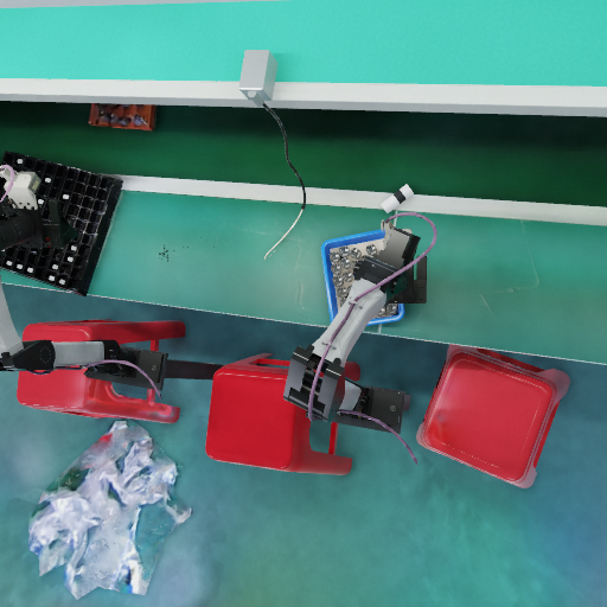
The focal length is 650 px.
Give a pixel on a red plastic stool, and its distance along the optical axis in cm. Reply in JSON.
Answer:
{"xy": [481, 400], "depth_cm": 166.2}

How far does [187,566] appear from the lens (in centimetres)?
236.5

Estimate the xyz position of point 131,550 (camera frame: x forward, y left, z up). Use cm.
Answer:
(240.3, 63.6, -91.1)

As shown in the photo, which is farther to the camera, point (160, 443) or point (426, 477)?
point (160, 443)

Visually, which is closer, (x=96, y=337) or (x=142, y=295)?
(x=142, y=295)

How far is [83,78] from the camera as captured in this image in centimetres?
120.5

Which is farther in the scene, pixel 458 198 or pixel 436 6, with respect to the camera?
pixel 458 198

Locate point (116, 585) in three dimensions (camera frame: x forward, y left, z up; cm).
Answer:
(241.4, 69.2, -104.3)

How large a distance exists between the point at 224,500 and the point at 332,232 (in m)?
1.222

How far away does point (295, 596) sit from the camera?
2236 mm

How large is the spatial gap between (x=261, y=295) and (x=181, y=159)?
1.484 ft

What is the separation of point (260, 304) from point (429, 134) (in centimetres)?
58.2

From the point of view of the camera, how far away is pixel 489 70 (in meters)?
0.983

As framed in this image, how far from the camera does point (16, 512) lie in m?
2.608

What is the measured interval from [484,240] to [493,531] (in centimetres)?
107.2

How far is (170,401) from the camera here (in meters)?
2.470

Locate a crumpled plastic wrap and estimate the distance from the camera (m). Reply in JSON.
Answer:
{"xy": [96, 498], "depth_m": 2.462}

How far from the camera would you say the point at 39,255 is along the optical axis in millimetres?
1794

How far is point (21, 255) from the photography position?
1831 mm
